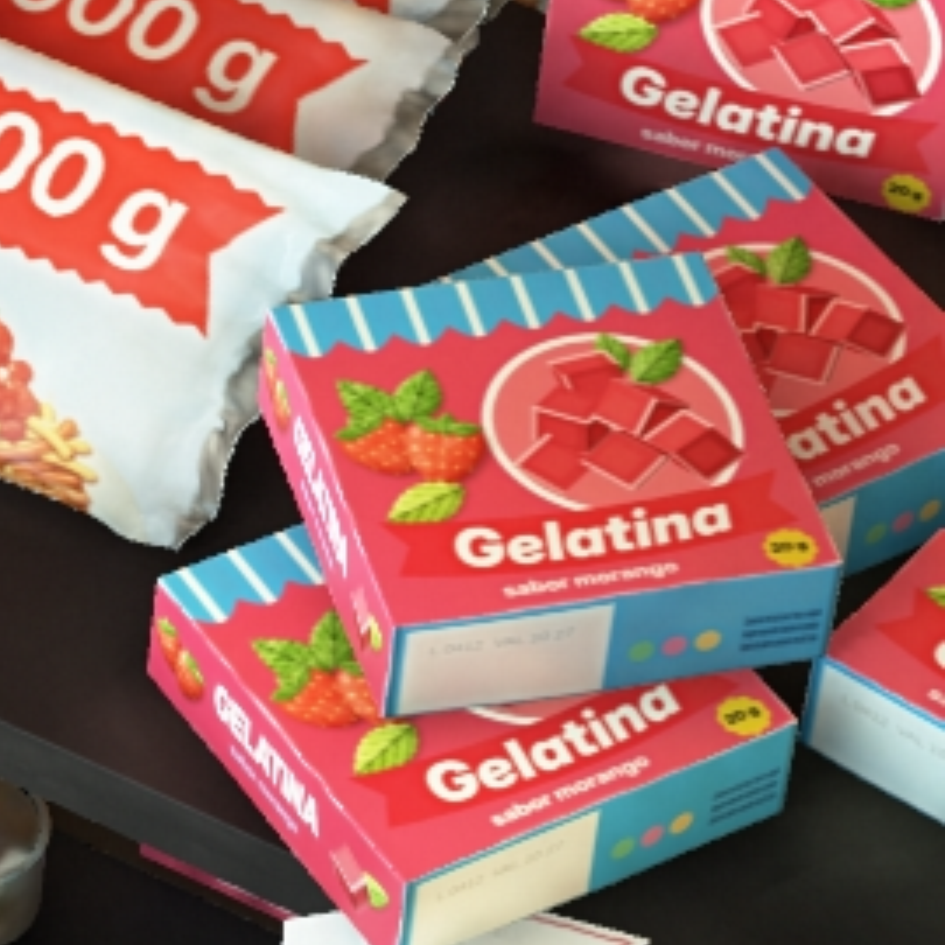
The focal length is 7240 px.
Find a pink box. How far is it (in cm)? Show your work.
Pixel: (593, 768)
Endpoints: (154, 681), (685, 852)
Apparent span = √((685 − 154)² + (852 − 681)²) = 558 px
True span ≈ 10.7 cm
Distance from the camera = focal length × true span / apparent span = 7240 × 10.7 / 558 = 138.8 cm
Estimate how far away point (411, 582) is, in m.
1.35
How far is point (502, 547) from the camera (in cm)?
135.4
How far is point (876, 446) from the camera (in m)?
1.41
